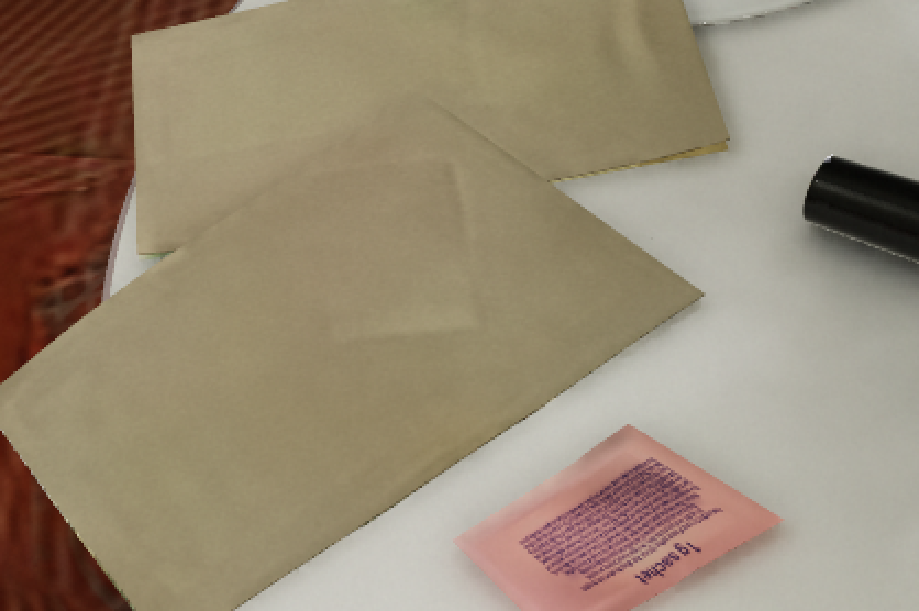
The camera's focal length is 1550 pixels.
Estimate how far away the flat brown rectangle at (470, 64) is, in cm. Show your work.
Real span ≈ 16.7 cm
Endpoints: (134, 128), (689, 24)
Span in the image = √((689 - 134)² + (128 - 24)²) = 565 px
Depth = focal length · real span / span in the image = 1550 · 16.7 / 565 = 45.8 cm
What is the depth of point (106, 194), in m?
0.887
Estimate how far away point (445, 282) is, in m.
0.409
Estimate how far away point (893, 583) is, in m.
0.332
